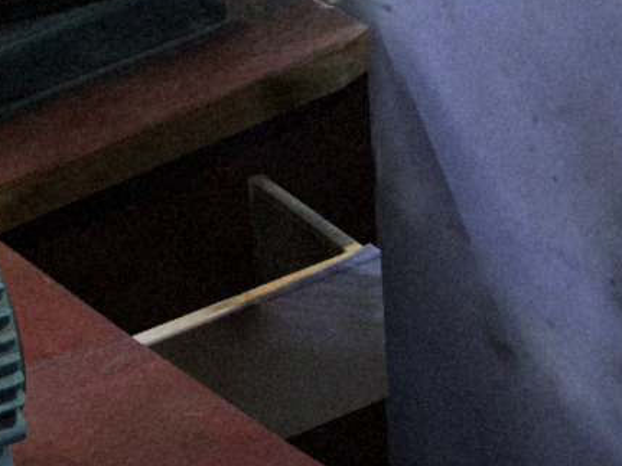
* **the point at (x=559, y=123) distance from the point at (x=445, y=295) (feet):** 0.9
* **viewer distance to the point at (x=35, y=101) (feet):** 11.2
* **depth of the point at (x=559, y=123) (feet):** 10.9
